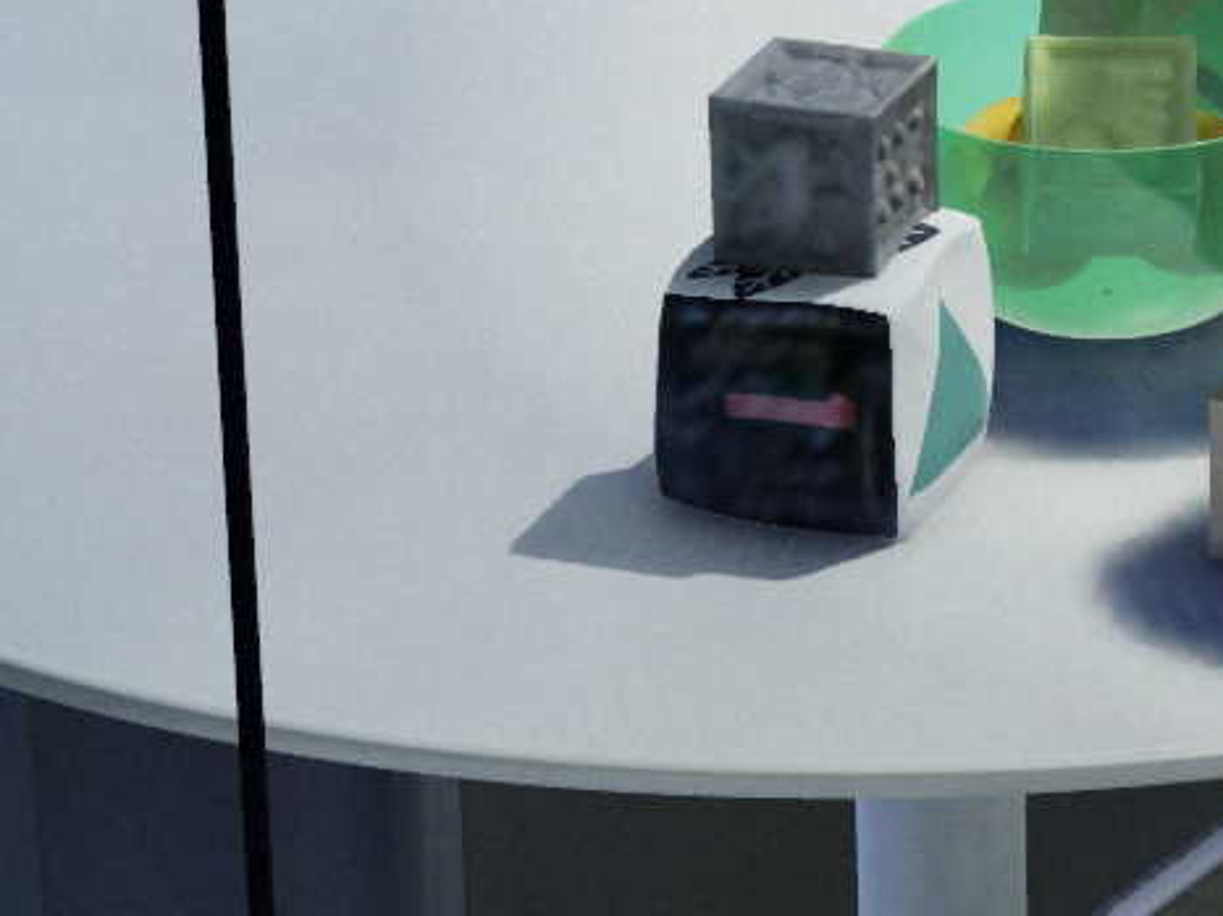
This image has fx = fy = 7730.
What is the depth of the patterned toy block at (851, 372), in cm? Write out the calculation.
True size ≈ 10.4 cm
Endpoints: (656, 372), (991, 372)
Apparent size = 991 - 656 = 335 px
Distance = focal length · true size / apparent size = 7730 · 10.4 / 335 = 240.0 cm
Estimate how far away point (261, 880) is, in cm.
179.4
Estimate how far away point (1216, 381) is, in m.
2.436
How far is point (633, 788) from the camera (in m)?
2.179
